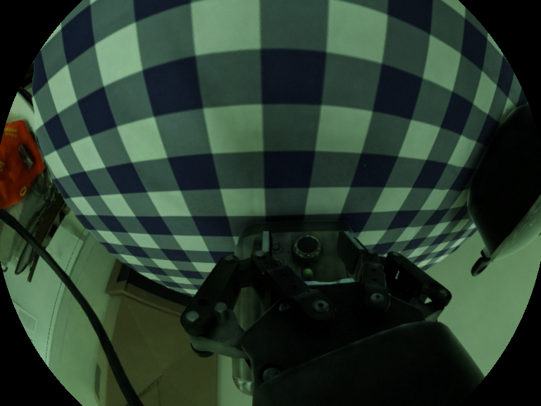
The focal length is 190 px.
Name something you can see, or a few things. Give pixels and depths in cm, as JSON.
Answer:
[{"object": "black cooking pot", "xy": [485, 190], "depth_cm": 12.9}]

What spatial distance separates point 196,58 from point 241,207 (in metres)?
0.146

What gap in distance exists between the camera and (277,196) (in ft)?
0.615

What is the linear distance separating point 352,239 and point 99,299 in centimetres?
104.3

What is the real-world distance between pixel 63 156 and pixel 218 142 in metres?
0.215

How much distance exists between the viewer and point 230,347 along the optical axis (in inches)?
2.29

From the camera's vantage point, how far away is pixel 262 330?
61 millimetres

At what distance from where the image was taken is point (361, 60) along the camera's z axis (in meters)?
0.095

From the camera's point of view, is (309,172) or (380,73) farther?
(309,172)

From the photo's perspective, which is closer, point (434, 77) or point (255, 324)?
point (255, 324)

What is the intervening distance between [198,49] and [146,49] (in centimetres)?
4.0

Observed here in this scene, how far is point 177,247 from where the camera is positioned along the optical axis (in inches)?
10.26

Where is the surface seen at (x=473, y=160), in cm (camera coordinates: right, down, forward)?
(27.2, -5.7, 14.5)

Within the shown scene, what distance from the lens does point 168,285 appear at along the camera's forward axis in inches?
15.85

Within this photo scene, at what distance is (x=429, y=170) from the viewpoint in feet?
0.535

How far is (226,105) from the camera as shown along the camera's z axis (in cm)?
12.2

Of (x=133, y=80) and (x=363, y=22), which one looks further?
(x=133, y=80)

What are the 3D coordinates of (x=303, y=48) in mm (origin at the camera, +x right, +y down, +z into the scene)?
(22, -99, 94)
